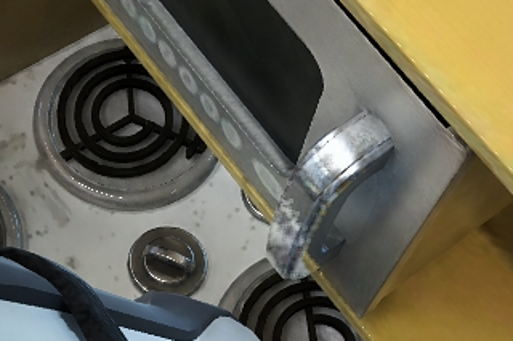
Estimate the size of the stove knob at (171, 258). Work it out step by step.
Actual size: about 3.5 cm
Endpoints: (150, 280), (187, 243)
Apparent size = sqrt((187 - 150)^2 + (280 - 243)^2) = 52 px
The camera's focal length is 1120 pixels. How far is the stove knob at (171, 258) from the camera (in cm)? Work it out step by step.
Distance from the camera = focal length * actual size / apparent size = 1120 * 3.5 / 52 = 75.4 cm
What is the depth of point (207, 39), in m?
0.491
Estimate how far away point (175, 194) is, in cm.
76.0
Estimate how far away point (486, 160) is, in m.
0.340
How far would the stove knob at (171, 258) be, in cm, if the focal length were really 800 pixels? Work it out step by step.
Distance from the camera = focal length * actual size / apparent size = 800 * 3.5 / 52 = 53.8 cm
